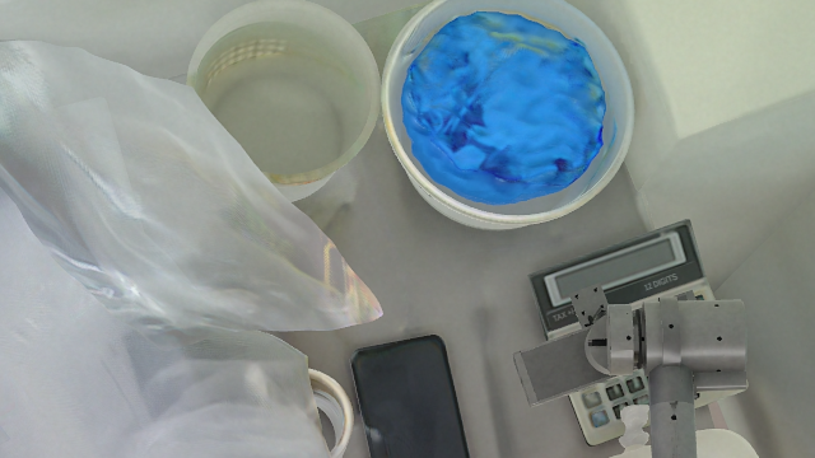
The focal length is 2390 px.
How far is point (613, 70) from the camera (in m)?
1.979
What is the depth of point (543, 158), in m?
1.976
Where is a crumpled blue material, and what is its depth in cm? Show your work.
Position in the image: (480, 139)
Opposite edges: (402, 108), (605, 108)
Apparent size = 605 - 402 = 203 px
Actual size ≈ 17.1 cm
Distance = focal length × actual size / apparent size = 2390 × 17.1 / 203 = 201.3 cm
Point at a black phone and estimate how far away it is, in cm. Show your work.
Position in the image: (387, 382)
Opposite edges: (360, 414), (455, 394)
Apparent size = √((455 - 360)² + (414 - 394)²) = 97 px
Actual size ≈ 8.2 cm
Distance = focal length × actual size / apparent size = 2390 × 8.2 / 97 = 202.0 cm
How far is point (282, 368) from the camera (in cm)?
188.3
